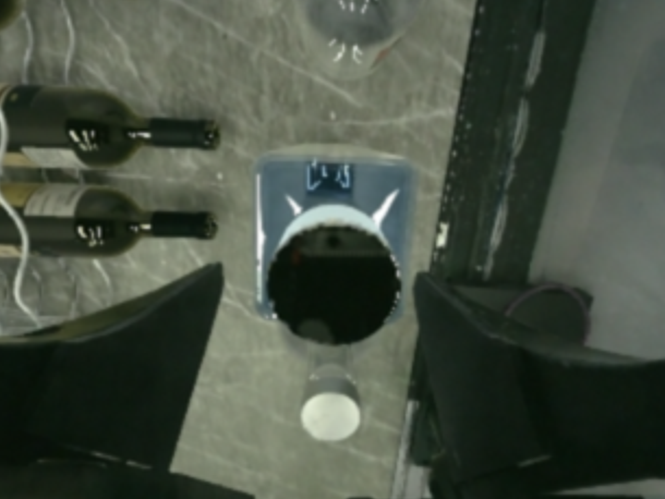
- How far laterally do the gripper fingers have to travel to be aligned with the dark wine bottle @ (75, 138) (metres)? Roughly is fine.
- left 0.22 m
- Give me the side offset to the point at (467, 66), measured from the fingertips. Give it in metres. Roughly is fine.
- right 0.15 m
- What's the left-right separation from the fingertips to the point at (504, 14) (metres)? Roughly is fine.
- right 0.18 m
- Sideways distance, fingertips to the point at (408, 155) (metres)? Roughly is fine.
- right 0.09 m
